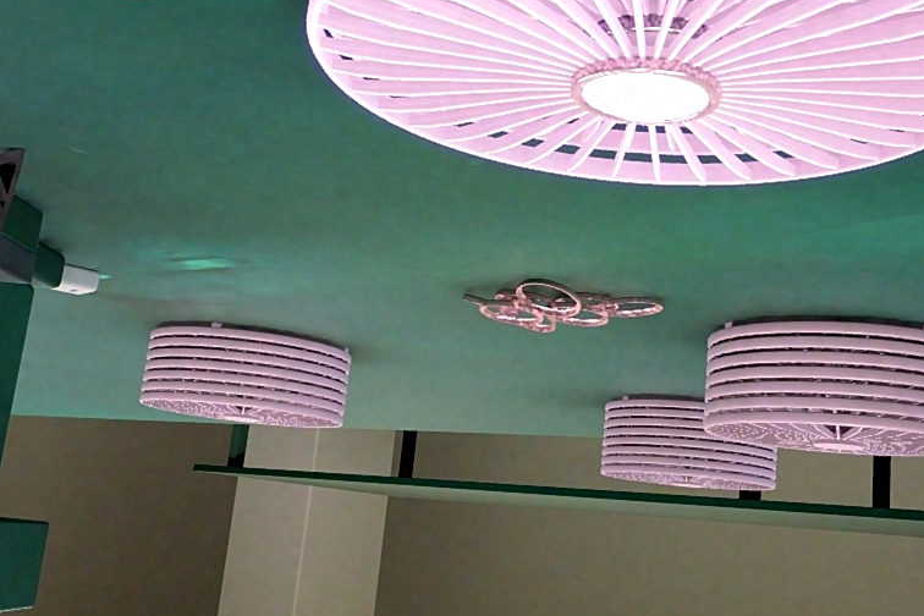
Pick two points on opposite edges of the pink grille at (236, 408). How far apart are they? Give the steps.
True size: about 13.6 cm
Edges: (140, 397), (343, 422)
Size in the image = sqrt((343 - 140)^2 + (422 - 397)^2) = 205 px
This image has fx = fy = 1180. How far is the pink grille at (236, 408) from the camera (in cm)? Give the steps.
Distance = focal length * true size / size in the image = 1180 * 13.6 / 205 = 78.3 cm
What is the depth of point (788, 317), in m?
0.59
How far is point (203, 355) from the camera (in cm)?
77.3
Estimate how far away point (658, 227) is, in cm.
44.9
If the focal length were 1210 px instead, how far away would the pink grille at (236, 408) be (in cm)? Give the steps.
Distance = focal length * true size / size in the image = 1210 * 13.6 / 205 = 80.3 cm
